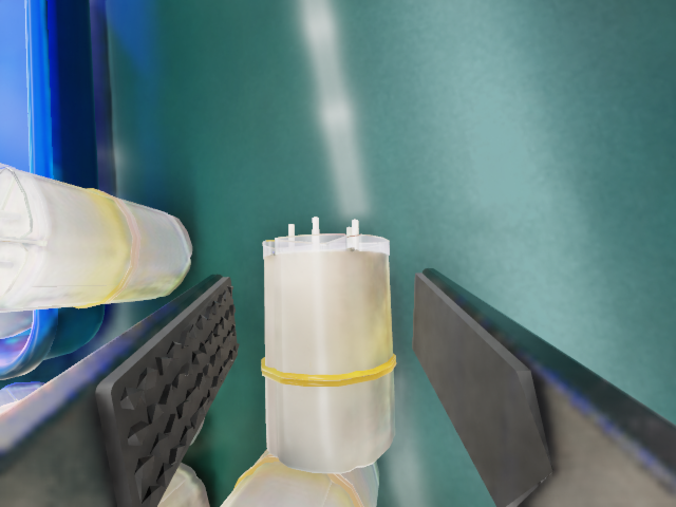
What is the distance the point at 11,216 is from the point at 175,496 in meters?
0.10

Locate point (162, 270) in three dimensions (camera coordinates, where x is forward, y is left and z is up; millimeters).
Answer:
(113, 66, -7)

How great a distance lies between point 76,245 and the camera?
3.27 inches

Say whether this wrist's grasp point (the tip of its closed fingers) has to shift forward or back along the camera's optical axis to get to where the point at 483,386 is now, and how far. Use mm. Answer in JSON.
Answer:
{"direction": "back", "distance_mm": 40}

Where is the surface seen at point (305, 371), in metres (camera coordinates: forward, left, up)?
(0.075, 0.008, -0.029)

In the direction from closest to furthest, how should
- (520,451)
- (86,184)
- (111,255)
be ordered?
(520,451), (111,255), (86,184)

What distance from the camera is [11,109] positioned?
0.16 meters

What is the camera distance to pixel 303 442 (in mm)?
74

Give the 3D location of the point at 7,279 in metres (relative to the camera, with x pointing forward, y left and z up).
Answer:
(0.077, 0.084, -0.007)

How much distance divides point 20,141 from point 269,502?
0.20 meters

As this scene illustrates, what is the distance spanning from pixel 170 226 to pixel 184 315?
74 mm

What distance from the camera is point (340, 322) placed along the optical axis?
0.07m

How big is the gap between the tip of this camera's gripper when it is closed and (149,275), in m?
0.07

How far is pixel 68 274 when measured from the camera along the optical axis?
8.3 centimetres

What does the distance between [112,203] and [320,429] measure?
0.10 m

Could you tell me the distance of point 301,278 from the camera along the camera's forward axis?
3.05 inches

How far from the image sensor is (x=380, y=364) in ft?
0.27

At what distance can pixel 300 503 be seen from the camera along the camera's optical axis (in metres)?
0.07

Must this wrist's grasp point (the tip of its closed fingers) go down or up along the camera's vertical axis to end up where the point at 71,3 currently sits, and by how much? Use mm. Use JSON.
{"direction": "up", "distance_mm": 133}

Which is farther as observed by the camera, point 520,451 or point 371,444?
point 371,444

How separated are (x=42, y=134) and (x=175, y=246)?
6.5cm

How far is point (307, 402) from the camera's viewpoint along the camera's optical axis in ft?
0.24

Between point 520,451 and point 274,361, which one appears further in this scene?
point 274,361

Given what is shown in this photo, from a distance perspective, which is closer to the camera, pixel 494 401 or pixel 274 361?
pixel 494 401

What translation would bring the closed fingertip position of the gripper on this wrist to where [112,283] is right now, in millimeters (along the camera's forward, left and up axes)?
(7, 69, 8)

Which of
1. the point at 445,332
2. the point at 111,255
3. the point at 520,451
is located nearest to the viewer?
the point at 520,451

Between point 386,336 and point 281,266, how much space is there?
0.114 feet
